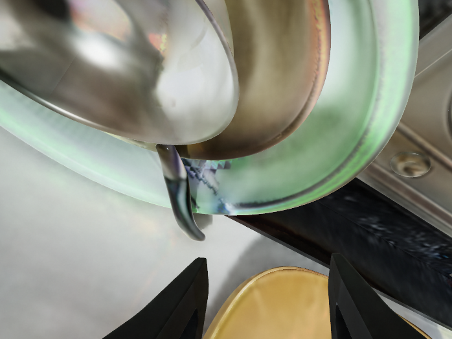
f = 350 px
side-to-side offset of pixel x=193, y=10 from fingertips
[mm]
Left by 44 millimetres.
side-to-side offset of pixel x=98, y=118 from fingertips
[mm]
Left by 111 millimetres.
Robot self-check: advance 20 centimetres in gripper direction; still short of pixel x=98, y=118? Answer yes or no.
No.
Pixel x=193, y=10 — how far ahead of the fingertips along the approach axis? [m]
0.12 metres.
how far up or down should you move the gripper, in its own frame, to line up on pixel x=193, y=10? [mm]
Up by 68 millimetres.
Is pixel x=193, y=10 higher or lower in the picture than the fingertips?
Higher.
